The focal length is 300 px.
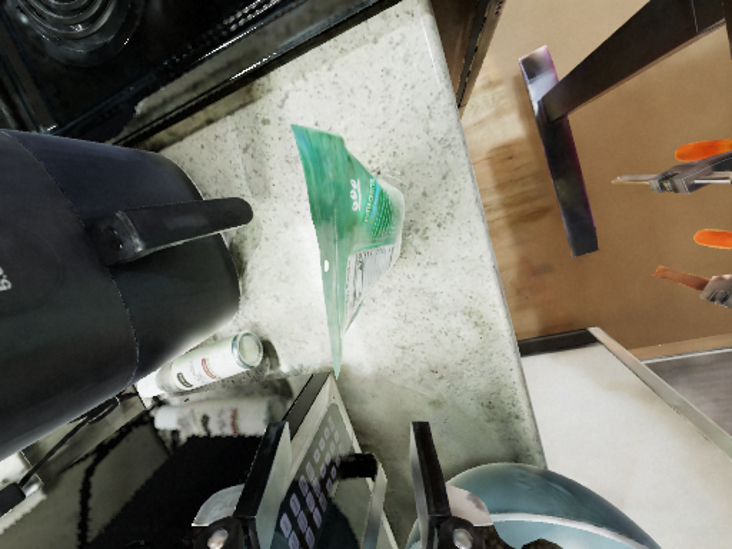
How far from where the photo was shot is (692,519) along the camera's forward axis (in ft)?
1.738

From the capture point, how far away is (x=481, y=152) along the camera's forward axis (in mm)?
1072

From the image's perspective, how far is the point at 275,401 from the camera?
1.170ft

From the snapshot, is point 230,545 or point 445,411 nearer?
point 230,545

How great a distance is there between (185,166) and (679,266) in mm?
1481

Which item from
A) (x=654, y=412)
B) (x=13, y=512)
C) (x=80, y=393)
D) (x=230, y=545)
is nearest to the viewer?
(x=230, y=545)

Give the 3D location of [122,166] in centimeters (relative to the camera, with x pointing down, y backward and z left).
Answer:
(-10.8, -29.9, 24.5)

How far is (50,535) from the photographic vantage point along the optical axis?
25.9 centimetres

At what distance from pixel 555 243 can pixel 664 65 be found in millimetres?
595

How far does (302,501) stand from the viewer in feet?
0.869

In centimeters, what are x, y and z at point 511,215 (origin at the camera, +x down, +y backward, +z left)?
(-22.0, -110.6, -53.9)

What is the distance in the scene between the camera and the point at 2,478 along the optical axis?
1.152 feet

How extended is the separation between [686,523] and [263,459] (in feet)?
2.718

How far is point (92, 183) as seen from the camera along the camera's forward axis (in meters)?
0.262

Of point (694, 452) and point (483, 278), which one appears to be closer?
point (483, 278)

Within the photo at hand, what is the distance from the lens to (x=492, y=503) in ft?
0.937

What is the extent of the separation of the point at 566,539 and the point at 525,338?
0.912 metres

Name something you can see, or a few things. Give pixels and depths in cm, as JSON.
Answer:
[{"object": "green bag", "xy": [353, 200], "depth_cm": 20.4}, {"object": "bottle", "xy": [238, 355], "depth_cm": 38.1}]
